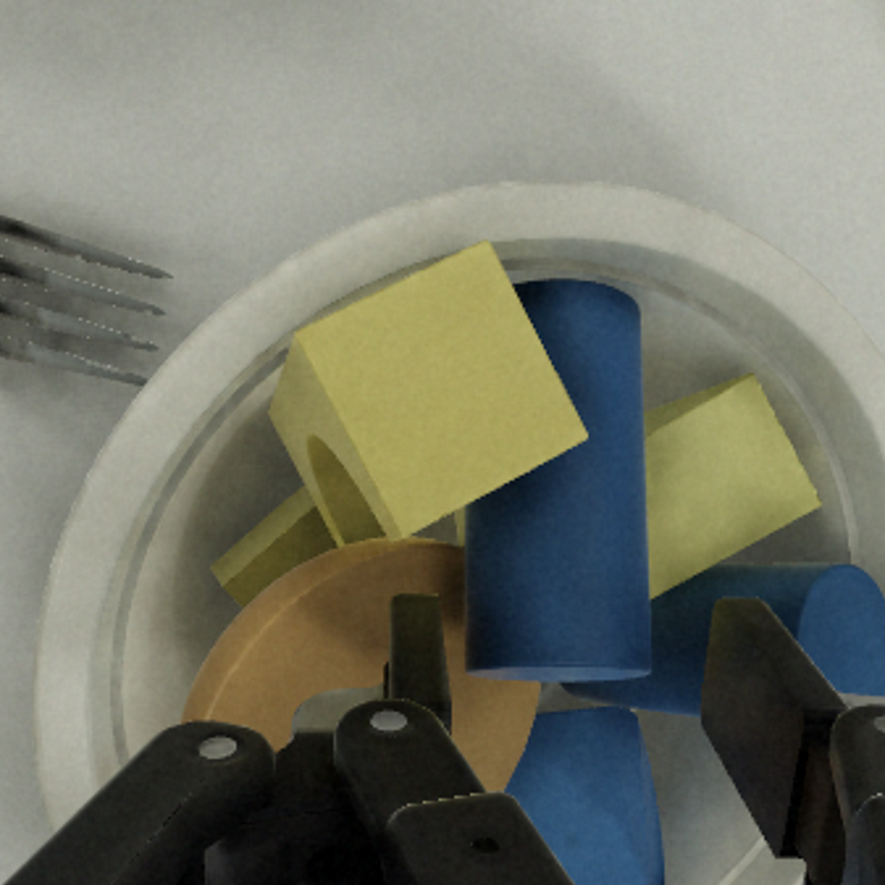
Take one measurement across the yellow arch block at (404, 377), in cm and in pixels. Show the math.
Physical size: about 3.0 cm
Endpoints: (364, 296), (467, 503)
Size in pixels = sqrt((467 - 364)^2 + (503 - 296)^2) = 231 px
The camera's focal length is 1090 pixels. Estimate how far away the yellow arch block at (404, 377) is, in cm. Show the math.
Distance from the camera = focal length * physical size / size in pixels = 1090 * 3.0 / 231 = 14.2 cm
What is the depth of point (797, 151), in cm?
23.0
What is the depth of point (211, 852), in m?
0.11
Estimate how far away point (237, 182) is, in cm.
19.8
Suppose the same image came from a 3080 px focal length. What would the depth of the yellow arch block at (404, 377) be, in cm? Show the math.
Distance from the camera = focal length * physical size / size in pixels = 3080 * 3.0 / 231 = 40.0 cm
